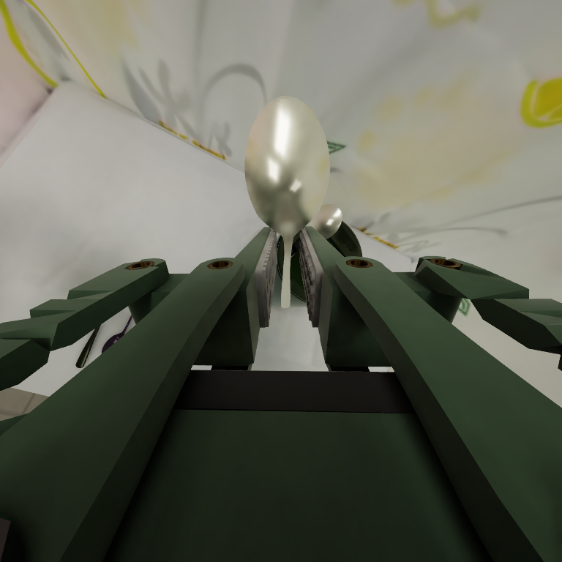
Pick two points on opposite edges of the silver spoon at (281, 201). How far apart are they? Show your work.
Actual size ≈ 3.4 cm
Endpoints: (251, 201), (322, 201)
Size in the image = 322 - 251 = 71 px
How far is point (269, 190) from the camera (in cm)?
8.6
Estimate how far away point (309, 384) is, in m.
0.024
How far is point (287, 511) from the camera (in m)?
0.014
